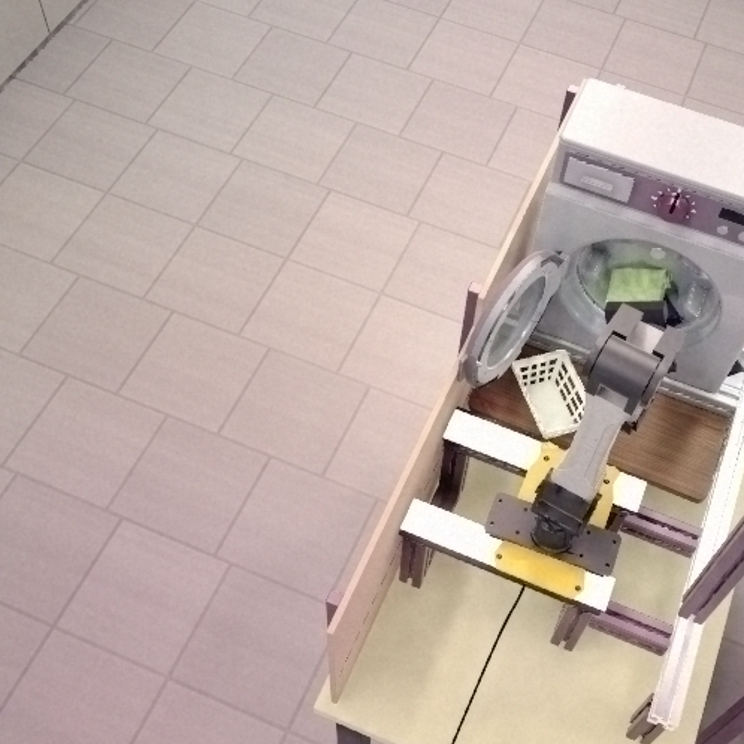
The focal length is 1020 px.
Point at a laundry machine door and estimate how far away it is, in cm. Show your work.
Pixel: (487, 350)
Edge pixels: (470, 385), (550, 251)
Size in pixels = √((550 - 470)² + (385 - 251)²) = 156 px
Physical size ≈ 24.0 cm
Depth = focal length · physical size / size in pixels = 1020 · 24.0 / 156 = 156.9 cm
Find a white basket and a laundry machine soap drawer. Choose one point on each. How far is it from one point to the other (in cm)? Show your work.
White basket: pixel (544, 407), depth ≈ 179.2 cm
Laundry machine soap drawer: pixel (575, 177), depth ≈ 152.0 cm
Gap across the image ≈ 35.0 cm
Depth gap = 179.2 - 152.0 = 27.2 cm
Total distance = √(gap across the image² + depth gap²) = √(35.0² + 27.2²) = 44.3 cm
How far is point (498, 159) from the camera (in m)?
3.309
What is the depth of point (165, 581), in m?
2.479
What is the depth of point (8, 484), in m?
2.589
